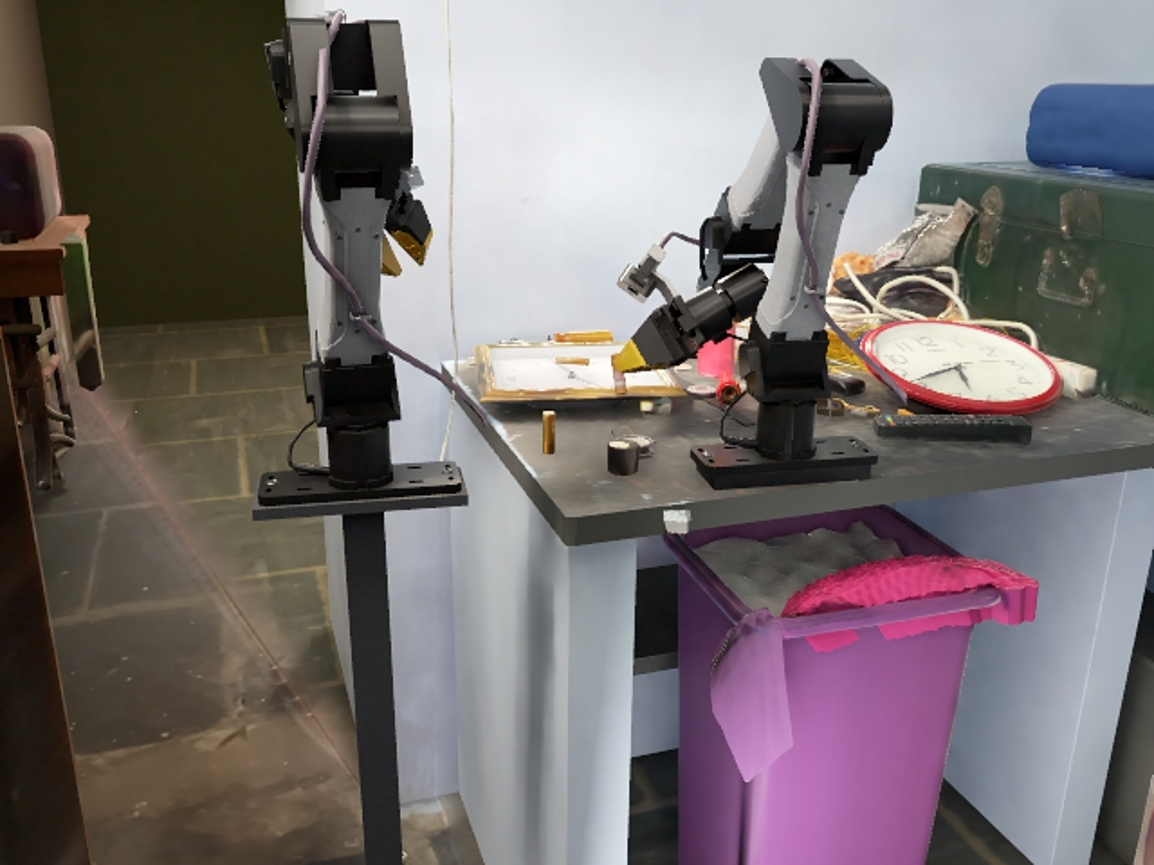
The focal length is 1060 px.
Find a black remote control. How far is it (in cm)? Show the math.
Pixel: (951, 424)
Edges: (873, 424), (1031, 430)
Span in the image = √((1031 - 873)² + (430 - 424)²) = 158 px
Real span ≈ 18.5 cm
Distance from the camera = focal length · real span / span in the image = 1060 · 18.5 / 158 = 124.1 cm
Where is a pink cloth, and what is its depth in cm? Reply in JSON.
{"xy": [862, 582], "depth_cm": 121.2}
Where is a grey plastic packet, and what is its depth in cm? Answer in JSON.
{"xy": [915, 244], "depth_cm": 168.0}
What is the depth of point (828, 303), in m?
1.737
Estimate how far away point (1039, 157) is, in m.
1.662
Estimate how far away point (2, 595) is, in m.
1.138
